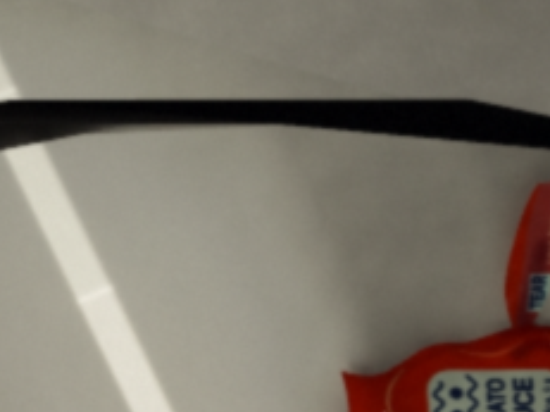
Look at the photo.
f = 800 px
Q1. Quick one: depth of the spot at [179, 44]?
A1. The spot at [179, 44] sits about 181 millimetres away.

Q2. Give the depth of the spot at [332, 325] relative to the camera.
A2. Its depth is about 180 millimetres.

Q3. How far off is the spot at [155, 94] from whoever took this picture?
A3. That's 183 millimetres.

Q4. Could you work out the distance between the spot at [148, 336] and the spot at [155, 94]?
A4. They're about 54 millimetres apart.

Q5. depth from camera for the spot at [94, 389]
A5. Estimated at 190 millimetres.

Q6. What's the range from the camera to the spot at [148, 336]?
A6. It's about 187 millimetres away.

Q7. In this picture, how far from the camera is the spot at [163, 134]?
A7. I'd say 183 millimetres.

